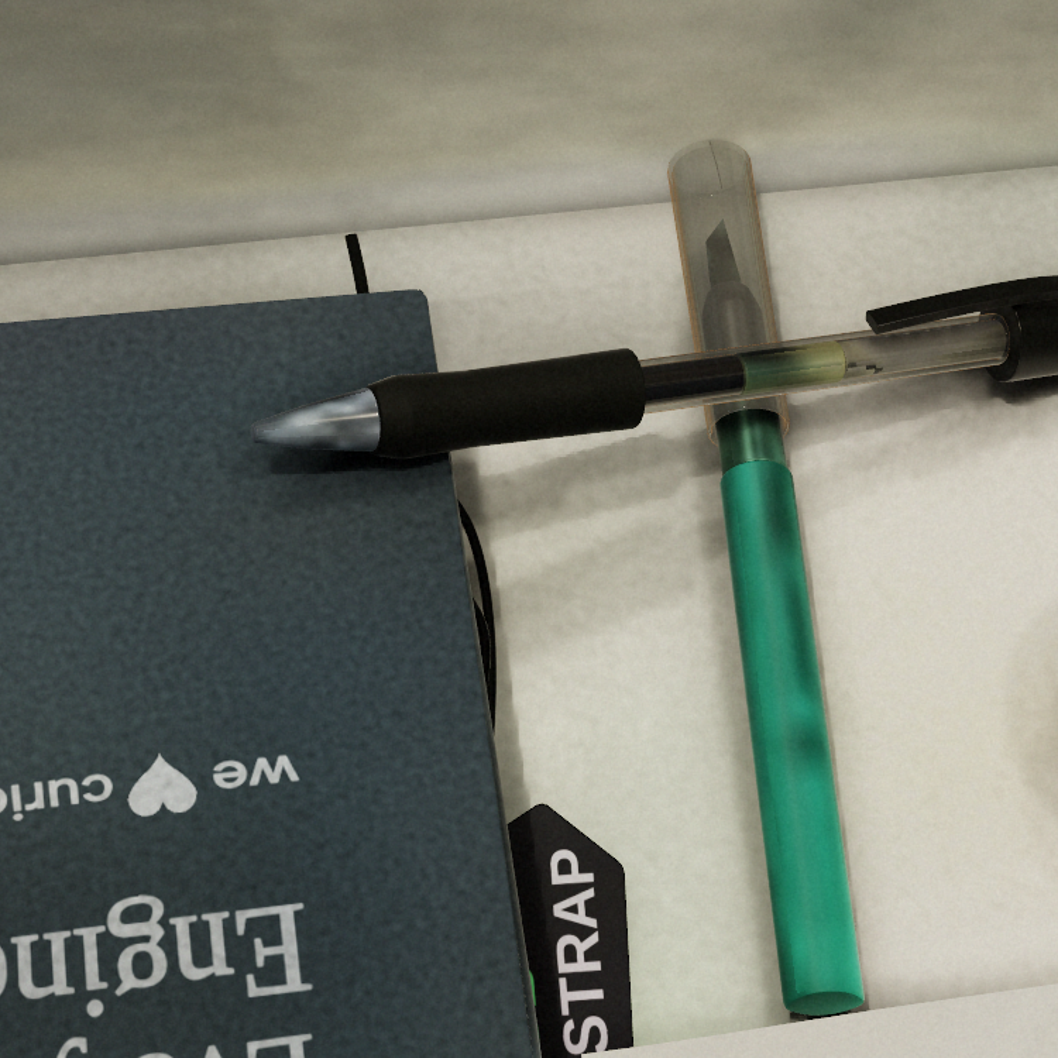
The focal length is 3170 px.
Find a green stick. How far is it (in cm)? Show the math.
Location: (796, 746)
Opposite edges: (747, 712), (823, 702)
Apparent size = sqrt((823 - 747)^2 + (712 - 702)^2) = 77 px
True size: about 1.0 cm
Depth = focal length * true size / apparent size = 3170 * 1.0 / 77 = 41.2 cm
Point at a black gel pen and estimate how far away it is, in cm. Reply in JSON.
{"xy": [593, 399], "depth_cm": 42.6}
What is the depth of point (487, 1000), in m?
0.381
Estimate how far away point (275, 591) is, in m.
0.413
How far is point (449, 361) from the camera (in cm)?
46.7
